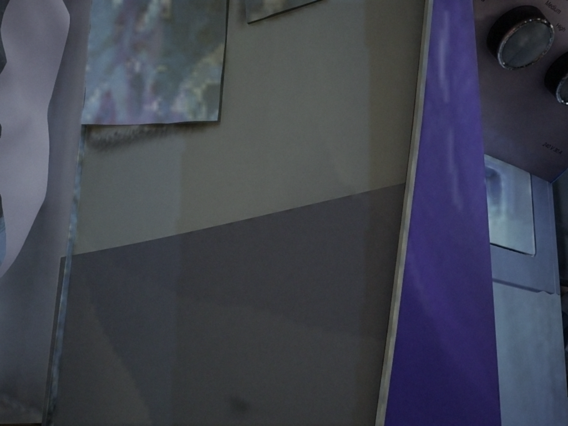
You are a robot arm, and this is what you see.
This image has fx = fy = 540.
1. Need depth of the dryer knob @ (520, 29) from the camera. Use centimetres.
45.6 centimeters
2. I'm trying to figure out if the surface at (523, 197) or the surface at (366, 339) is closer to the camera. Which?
the surface at (366, 339)
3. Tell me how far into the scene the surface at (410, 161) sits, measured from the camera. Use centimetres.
4.9 centimeters
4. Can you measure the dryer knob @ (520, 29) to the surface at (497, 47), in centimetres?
2.2 centimeters
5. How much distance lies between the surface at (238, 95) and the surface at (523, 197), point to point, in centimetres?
57.8 centimeters
